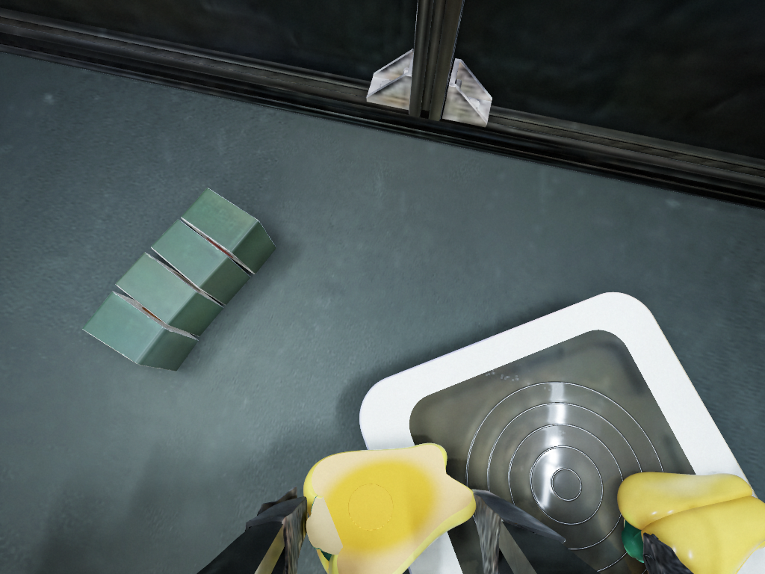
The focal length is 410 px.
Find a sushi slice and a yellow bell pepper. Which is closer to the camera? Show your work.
Sushi slice: at (155, 291), depth ≈ 20.3 cm
Yellow bell pepper: at (409, 494), depth ≈ 14.7 cm
Compare the depths: 14.7 < 20.3
Answer: yellow bell pepper
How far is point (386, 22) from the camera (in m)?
0.221
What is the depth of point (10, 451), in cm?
21.8
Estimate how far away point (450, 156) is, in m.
0.266
